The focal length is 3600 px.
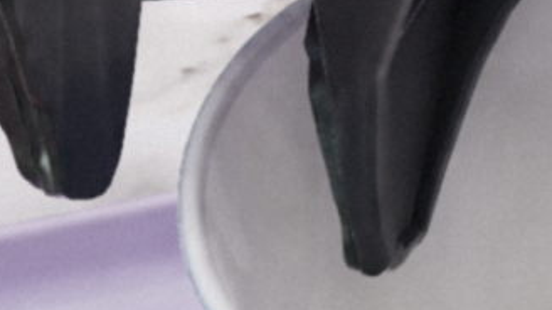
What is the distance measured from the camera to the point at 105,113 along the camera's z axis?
18.06 inches

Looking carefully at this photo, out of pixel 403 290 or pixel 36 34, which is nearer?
pixel 36 34

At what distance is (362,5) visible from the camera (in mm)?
399

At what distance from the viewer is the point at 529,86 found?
481 mm

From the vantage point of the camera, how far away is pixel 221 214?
452mm

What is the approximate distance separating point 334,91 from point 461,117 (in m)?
0.035

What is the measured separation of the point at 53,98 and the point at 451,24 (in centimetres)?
5.0

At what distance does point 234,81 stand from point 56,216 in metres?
0.111

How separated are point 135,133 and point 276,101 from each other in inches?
4.99

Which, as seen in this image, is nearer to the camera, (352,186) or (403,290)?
(352,186)

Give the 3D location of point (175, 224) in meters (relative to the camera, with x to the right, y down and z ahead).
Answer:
(-0.016, 0.011, 0.562)

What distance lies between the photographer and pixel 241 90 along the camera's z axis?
0.455m

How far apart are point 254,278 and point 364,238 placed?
0.132ft

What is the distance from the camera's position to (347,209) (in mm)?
430

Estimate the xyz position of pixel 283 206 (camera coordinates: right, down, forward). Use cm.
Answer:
(0.1, 0.7, 47.4)

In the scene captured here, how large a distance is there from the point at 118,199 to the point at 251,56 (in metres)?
0.127

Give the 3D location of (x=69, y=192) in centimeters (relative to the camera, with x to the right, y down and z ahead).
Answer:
(-2.6, 0.5, 45.4)

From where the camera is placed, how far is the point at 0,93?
444 mm

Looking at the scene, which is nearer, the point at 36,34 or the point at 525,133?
the point at 36,34

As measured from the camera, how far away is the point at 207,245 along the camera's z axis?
0.439 metres

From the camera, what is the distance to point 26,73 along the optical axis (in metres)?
0.438
